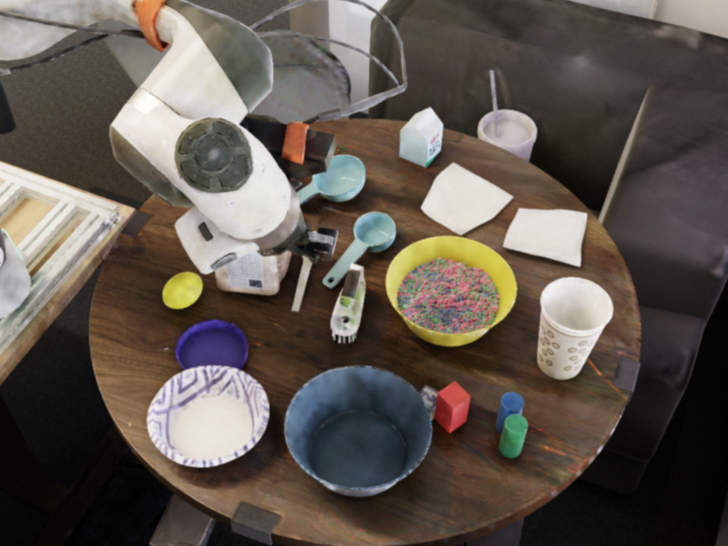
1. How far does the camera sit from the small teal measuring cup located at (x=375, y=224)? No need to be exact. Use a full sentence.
From where the picture was taken, the small teal measuring cup located at (x=375, y=224) is about 140 cm away.
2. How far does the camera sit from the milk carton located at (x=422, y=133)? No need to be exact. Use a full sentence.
From where the picture was taken, the milk carton located at (x=422, y=133) is about 146 cm away.
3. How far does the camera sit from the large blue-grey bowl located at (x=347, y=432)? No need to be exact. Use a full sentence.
From where the picture was taken, the large blue-grey bowl located at (x=347, y=432) is about 117 cm away.
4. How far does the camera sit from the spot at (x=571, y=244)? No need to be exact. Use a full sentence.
From where the picture was taken, the spot at (x=571, y=244) is about 139 cm away.
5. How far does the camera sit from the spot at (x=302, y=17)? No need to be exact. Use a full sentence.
From where the picture was taken, the spot at (x=302, y=17) is about 297 cm away.
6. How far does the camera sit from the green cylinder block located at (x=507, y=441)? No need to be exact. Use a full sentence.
From where the picture was taken, the green cylinder block located at (x=507, y=441) is about 113 cm away.
